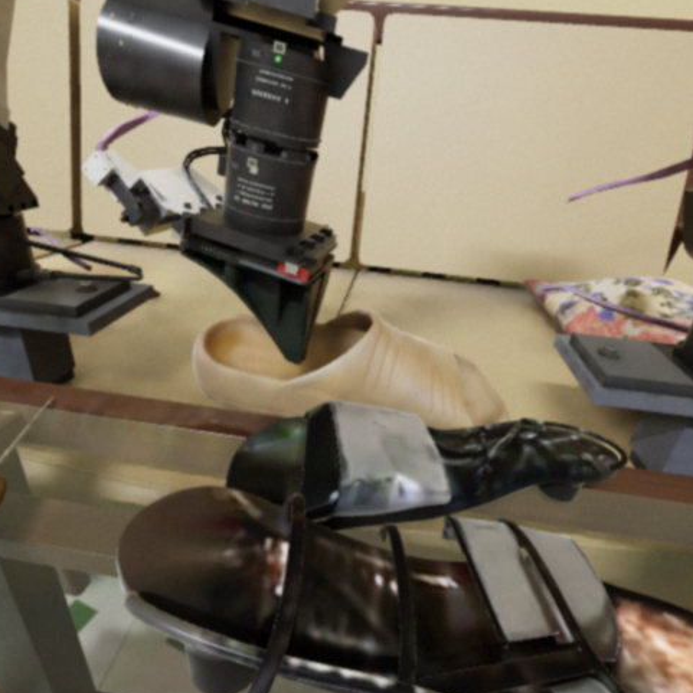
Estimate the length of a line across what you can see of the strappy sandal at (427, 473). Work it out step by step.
True span ≈ 18.3 cm
Edges: (233, 456), (581, 487)
Span in pixels = √((581 - 233)² + (487 - 456)²) = 349 px
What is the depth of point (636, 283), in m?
0.625
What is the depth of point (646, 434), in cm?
38.7
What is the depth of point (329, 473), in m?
0.199
